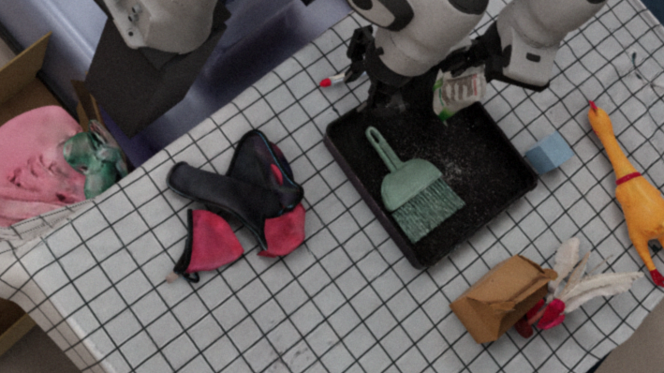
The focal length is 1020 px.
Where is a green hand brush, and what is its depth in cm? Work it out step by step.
Position in the image: (405, 186)
Edge pixels: (367, 128), (439, 224)
Size in the image = sqrt((439 - 367)^2 + (224 - 128)^2) = 120 px
Real size ≈ 19.5 cm
Depth = focal length * real size / size in the image = 1020 * 19.5 / 120 = 165.8 cm
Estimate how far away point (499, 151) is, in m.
1.762
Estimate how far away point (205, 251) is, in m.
1.540
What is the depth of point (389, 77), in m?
1.369
